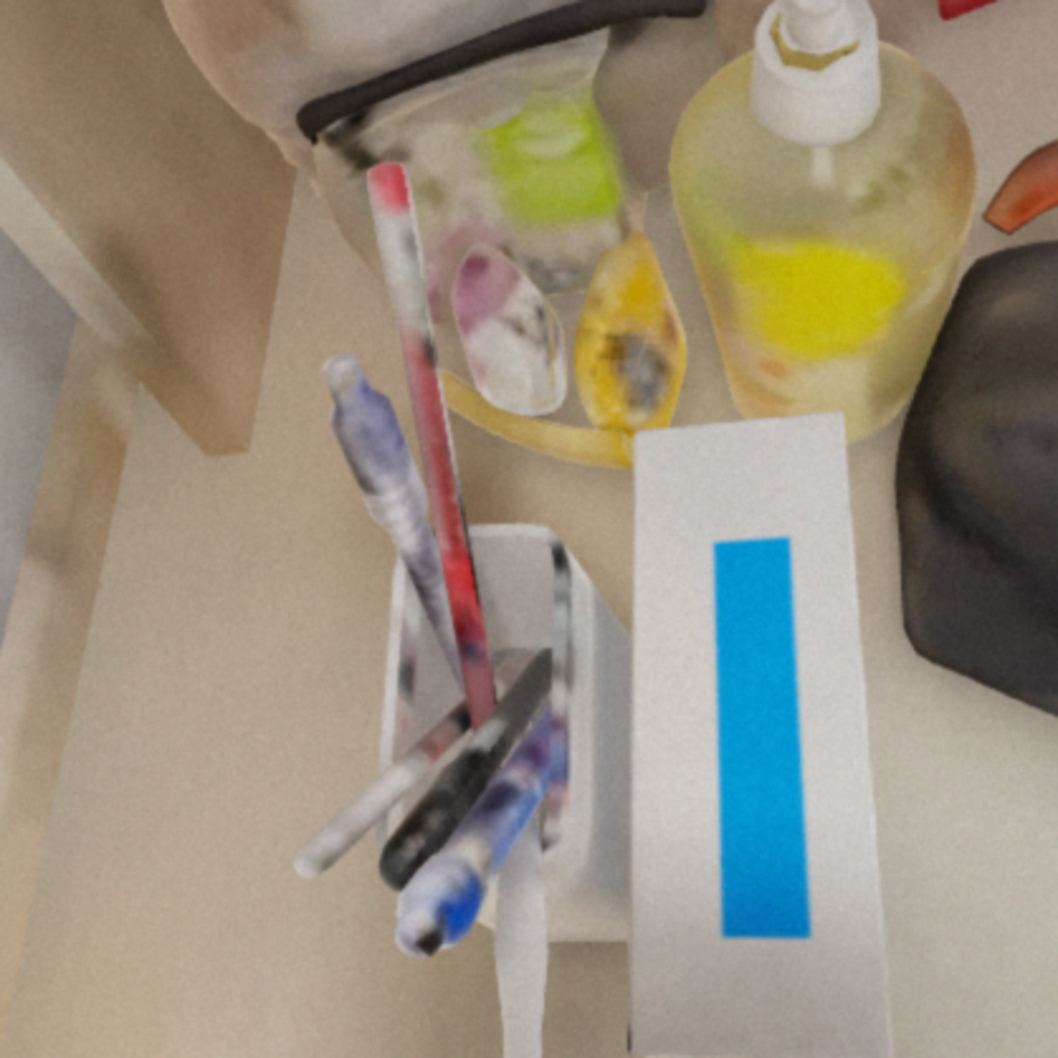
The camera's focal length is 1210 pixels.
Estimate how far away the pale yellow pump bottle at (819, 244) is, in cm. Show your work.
Real size ~ 7.0 cm
Edge pixels: (691, 255), (968, 233)
Size in pixels = sqrt((968 - 691)**2 + (255 - 233)**2) = 278 px
Depth = focal length * real size / size in pixels = 1210 * 7.0 / 278 = 30.5 cm
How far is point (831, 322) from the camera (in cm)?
32.0
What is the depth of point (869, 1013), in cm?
23.6
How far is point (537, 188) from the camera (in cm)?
39.0
